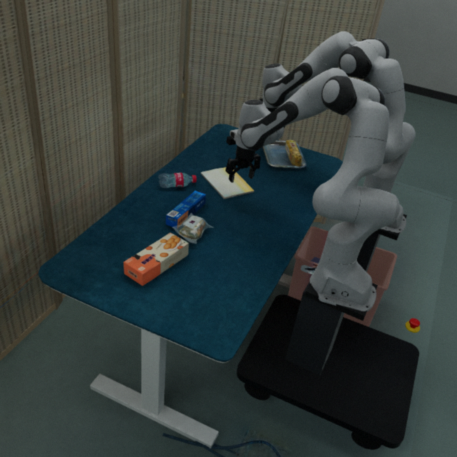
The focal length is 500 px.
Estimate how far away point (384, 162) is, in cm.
179.5
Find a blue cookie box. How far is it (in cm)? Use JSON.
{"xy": [185, 211], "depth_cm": 189.9}
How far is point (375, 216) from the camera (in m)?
1.45
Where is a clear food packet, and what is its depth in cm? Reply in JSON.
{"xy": [189, 230], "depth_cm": 181.2}
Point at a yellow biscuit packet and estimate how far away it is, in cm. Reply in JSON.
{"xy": [293, 157], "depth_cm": 233.2}
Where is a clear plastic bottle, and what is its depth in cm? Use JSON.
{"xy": [170, 178], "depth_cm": 206.2}
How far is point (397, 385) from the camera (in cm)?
215.6
